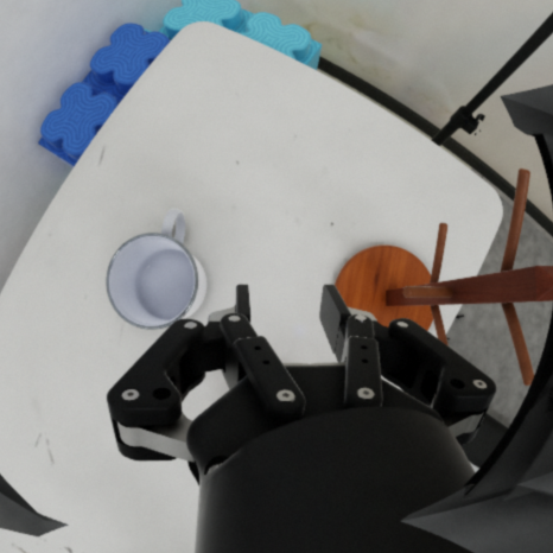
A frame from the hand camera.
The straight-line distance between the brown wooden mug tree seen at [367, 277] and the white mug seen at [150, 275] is 29 centimetres.
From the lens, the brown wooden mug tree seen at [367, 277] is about 50 centimetres away.
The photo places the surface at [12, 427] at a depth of 48 centimetres.
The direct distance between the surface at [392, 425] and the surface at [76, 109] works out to 69 centimetres.
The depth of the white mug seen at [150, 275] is 50 centimetres.
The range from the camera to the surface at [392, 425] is 7 centimetres.
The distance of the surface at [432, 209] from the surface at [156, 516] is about 61 centimetres.
